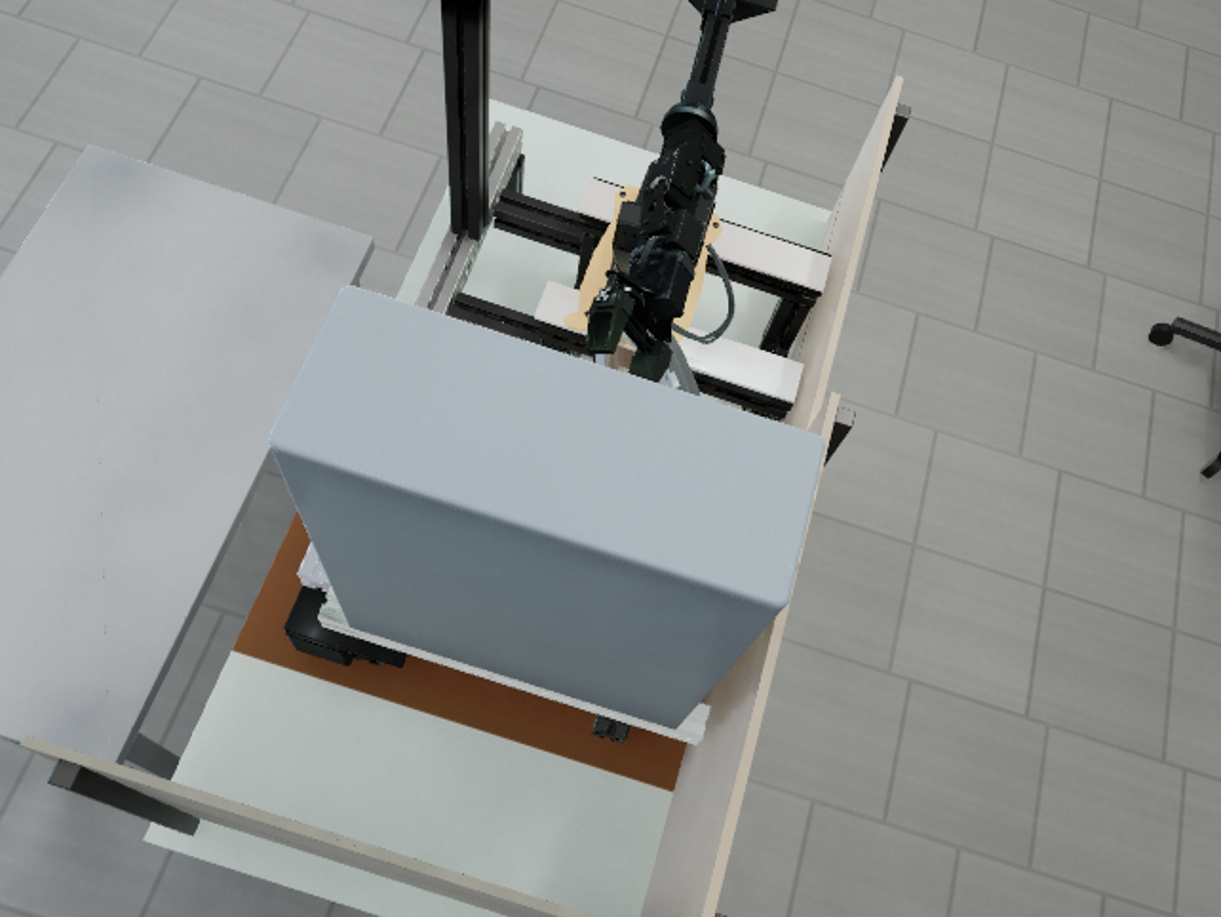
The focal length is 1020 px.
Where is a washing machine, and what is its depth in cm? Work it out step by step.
Location: (565, 493)
Endpoints: (272, 430), (789, 596)
Size in the image = sqrt((789 - 272)^2 + (596 - 430)^2) = 543 px
True size ≈ 37.5 cm
Distance = focal length * true size / size in the image = 1020 * 37.5 / 543 = 70.4 cm
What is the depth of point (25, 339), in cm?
132.3
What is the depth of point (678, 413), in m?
0.747
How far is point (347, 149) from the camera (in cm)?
244.0
